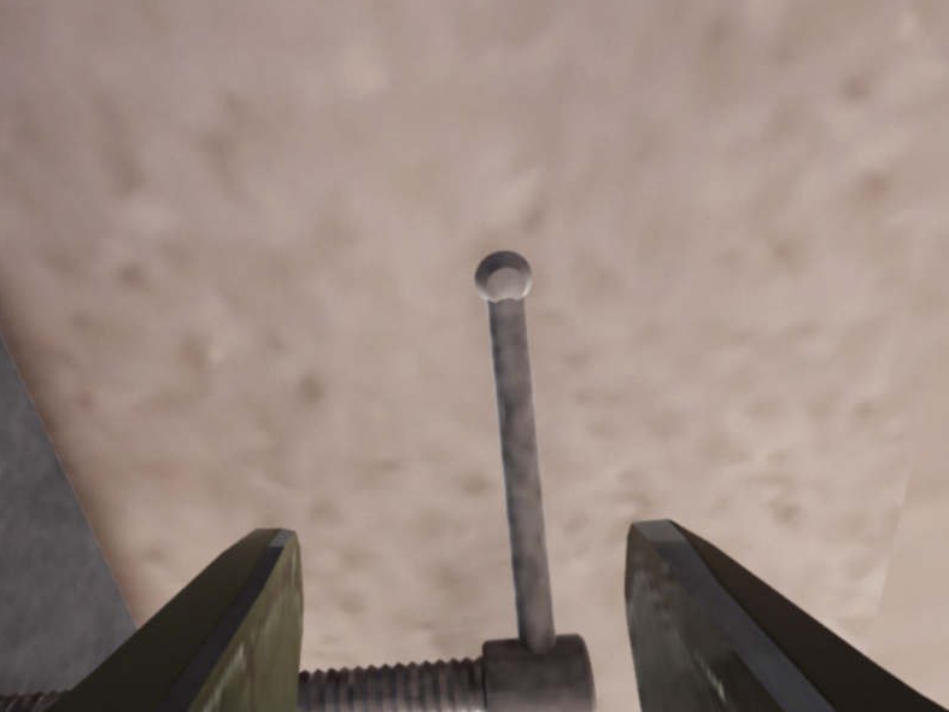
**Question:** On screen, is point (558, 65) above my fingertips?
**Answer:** Yes.

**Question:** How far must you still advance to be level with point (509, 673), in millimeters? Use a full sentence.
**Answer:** Projected onto the approach axis, the distance from the fingertips to point (509, 673) comes to 52 mm.

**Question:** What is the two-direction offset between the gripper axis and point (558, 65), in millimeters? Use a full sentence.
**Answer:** The alignment correction needed for point (558, 65) in the gripper frame is 26 mm to the right and 88 mm up.

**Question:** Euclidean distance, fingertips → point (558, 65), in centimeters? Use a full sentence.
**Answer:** Distance from the claw tips to point (558, 65) is estimated at 14.1 cm.

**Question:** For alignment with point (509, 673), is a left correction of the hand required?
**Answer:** No

